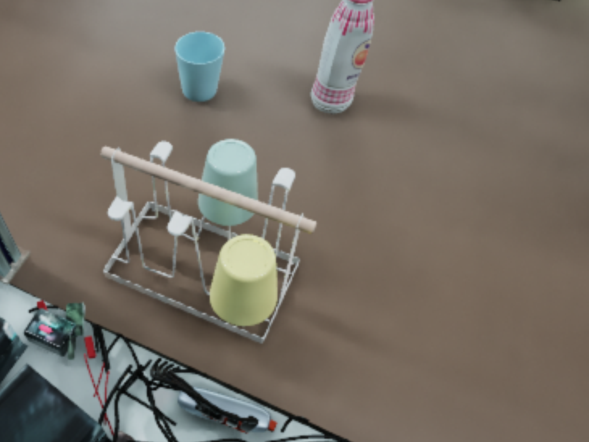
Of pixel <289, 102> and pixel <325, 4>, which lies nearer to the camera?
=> In the depth comparison of pixel <289, 102> and pixel <325, 4>, the closer one is pixel <289, 102>.
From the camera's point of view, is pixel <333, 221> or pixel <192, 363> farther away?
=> Checking pixel <192, 363> against pixel <333, 221>, the farther from the camera turns out to be pixel <333, 221>.
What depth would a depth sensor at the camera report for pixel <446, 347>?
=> Seen from the camera, pixel <446, 347> lies at a depth of 712 millimeters.
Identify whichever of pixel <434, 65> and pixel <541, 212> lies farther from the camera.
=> As for pixel <434, 65> and pixel <541, 212>, the farther away is pixel <434, 65>.
